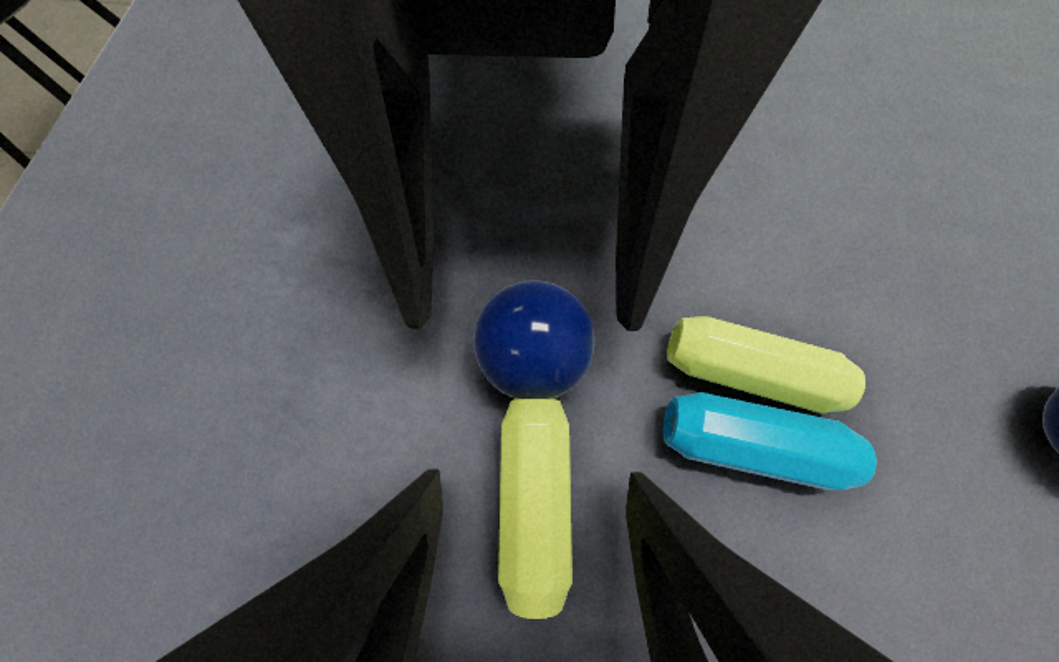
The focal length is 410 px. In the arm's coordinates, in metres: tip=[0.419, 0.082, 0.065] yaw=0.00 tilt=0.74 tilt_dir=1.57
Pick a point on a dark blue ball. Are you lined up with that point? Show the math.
Dark blue ball: pixel (533, 318)
Spot straight below the gripper: (534, 487)
Offset right in the picture ≈ 0.000 m
Offset up in the picture ≈ 0.040 m
Picture right, in the arm's axes = (cos(yaw), sin(yaw)) = (cos(0.00), sin(0.00)) = (1.000, 0.000)
Picture up, in the arm's axes = (-sin(yaw), cos(yaw)) = (0.000, 1.000)
Move = offset right × picture right + offset up × picture up = 0.000 × (1.000, 0.000) + 0.040 × (0.000, 1.000) = (0.000, 0.040) m
New position = tip + move = (0.419, 0.082) + (0.000, 0.040) = (0.419, 0.122) m
Length of the move = √(0.000² + 0.040²) = 0.040 m
Lined up (within 0.02 m)? 0.040 ≥ 0.02, so no
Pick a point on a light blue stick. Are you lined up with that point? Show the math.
Light blue stick: pixel (809, 441)
Spot straight below the gripper: (534, 487)
Offset right in the picture ≈ 0.071 m
Offset up in the picture ≈ 0.013 m
Picture right, in the arm's axes = (cos(yaw), sin(yaw)) = (cos(0.00), sin(0.00)) = (1.000, 0.000)
Picture up, in the arm's axes = (-sin(yaw), cos(yaw)) = (0.000, 1.000)
Move = offset right × picture right + offset up × picture up = 0.071 × (1.000, 0.000) + 0.013 × (0.000, 1.000) = (0.071, 0.013) m
New position = tip + move = (0.419, 0.082) + (0.071, 0.013) = (0.490, 0.095) m
Length of the move = √(0.071² + 0.013²) = 0.072 m
Lined up (within 0.02 m)? 0.072 ≥ 0.02, so no
